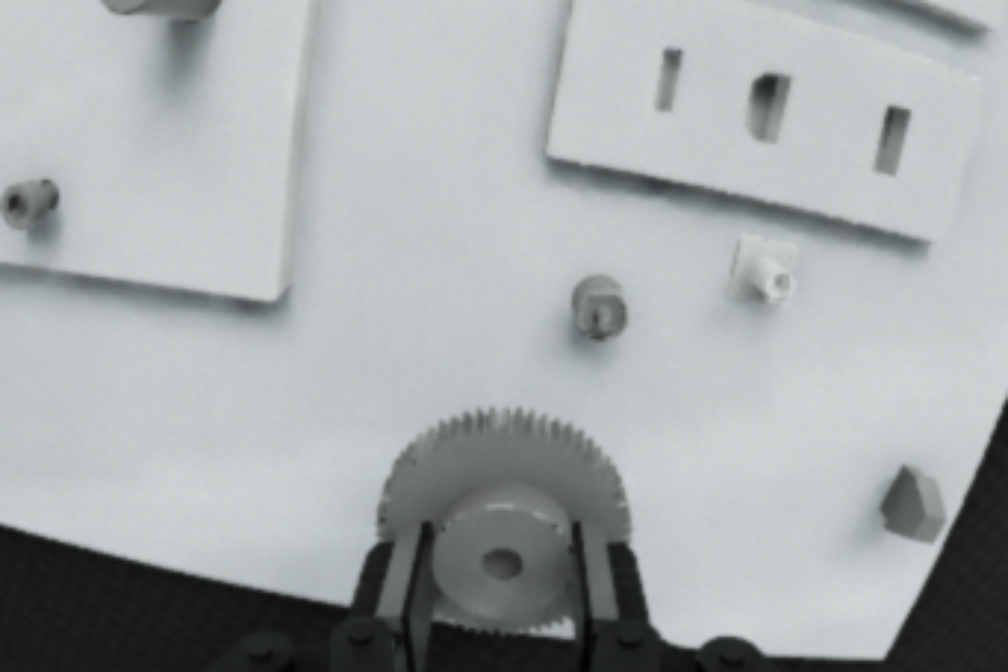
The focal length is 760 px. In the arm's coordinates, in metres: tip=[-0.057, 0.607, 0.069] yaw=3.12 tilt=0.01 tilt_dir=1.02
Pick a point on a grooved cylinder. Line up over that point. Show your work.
Grooved cylinder: at (599, 322)
Spot straight below the gripper: (508, 446)
Gap right in the picture ~ 0.024 m
Gap up in the picture ~ 0.047 m
Picture right, in the arm's axes = (cos(yaw), sin(yaw)) = (cos(3.12), sin(3.12)) = (-1.000, 0.022)
Picture up, in the arm's axes = (-sin(yaw), cos(yaw)) = (-0.022, -1.000)
Move = gap right * picture right + gap up * picture up = 0.024 * (-1.000, 0.022) + 0.047 * (-0.022, -1.000) = (-0.025, -0.046) m
New position = tip + move = (-0.057, 0.607) + (-0.025, -0.046) = (-0.082, 0.561) m
Distance to move = sqrt((-0.025)**2 + (-0.046)**2) = 0.052 m
Already lined up (within 0.02 m)? 0.052 >= 0.02, so no
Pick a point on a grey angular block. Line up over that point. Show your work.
Grey angular block: at (912, 487)
Spot straight below the gripper: (508, 446)
Gap right in the picture ~ 0.128 m
Gap up in the picture ~ -0.010 m
Picture right, in the arm's axes = (cos(yaw), sin(yaw)) = (cos(3.12), sin(3.12)) = (-1.000, 0.022)
Picture up, in the arm's axes = (-sin(yaw), cos(yaw)) = (-0.022, -1.000)
Move = gap right * picture right + gap up * picture up = 0.128 * (-1.000, 0.022) + (-0.010) * (-0.022, -1.000) = (-0.128, 0.013) m
New position = tip + move = (-0.057, 0.607) + (-0.128, 0.013) = (-0.185, 0.620) m
Distance to move = sqrt((-0.128)**2 + 0.013**2) = 0.129 m
Already lined up (within 0.02 m)? 0.129 >= 0.02, so no
